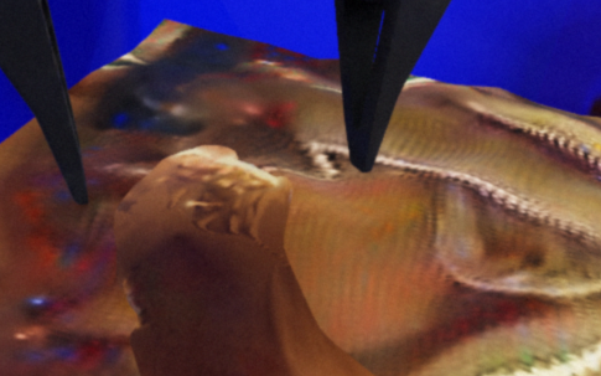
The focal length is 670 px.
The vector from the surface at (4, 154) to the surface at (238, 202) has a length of 12 cm.
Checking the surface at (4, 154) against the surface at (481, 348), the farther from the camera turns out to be the surface at (4, 154).
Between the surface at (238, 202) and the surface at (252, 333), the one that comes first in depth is the surface at (252, 333).
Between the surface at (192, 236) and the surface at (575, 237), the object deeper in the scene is the surface at (575, 237).
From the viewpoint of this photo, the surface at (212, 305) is 24 cm away.
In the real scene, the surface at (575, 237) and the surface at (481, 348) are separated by 11 cm, point to point.
